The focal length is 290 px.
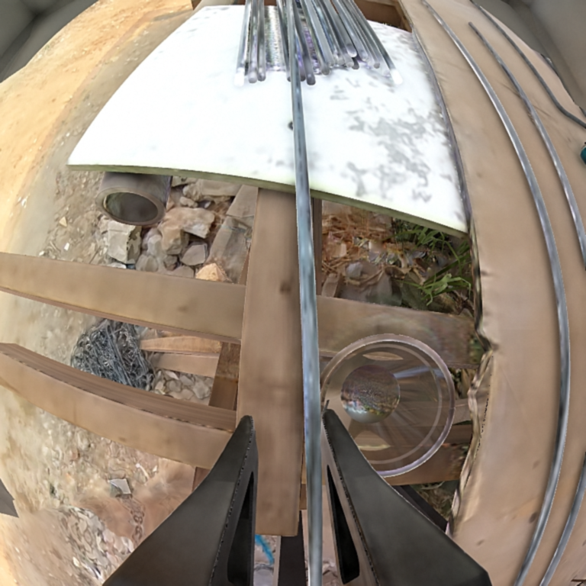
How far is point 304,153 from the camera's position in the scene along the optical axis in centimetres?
14.2

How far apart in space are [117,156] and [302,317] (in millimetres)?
157

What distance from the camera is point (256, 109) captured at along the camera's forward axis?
0.162 m

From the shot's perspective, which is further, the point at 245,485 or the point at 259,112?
the point at 259,112

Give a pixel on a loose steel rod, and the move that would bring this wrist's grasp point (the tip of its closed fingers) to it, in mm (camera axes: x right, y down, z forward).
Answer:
(307,242), offset (9, -70, 34)

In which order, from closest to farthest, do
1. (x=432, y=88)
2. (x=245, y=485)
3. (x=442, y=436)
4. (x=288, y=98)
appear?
(x=245, y=485)
(x=442, y=436)
(x=288, y=98)
(x=432, y=88)

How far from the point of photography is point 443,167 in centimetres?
16.1

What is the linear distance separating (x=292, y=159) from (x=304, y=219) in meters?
0.047

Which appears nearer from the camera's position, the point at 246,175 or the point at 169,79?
the point at 246,175

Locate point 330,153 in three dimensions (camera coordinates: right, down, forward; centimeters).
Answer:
(2.2, -8.3, 15.5)

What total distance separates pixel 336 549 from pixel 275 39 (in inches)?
13.55

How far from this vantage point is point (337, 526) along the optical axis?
0.224 ft

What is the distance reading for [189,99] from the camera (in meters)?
0.164

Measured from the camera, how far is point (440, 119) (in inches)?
6.90

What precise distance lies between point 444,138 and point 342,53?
11.3 cm

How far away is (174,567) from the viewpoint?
0.031 metres

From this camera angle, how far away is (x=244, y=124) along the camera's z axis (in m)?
0.158

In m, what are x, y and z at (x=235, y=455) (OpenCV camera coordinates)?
(-0.016, 0.045, 0.069)

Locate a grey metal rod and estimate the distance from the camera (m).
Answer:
(553, 99), 0.185 m
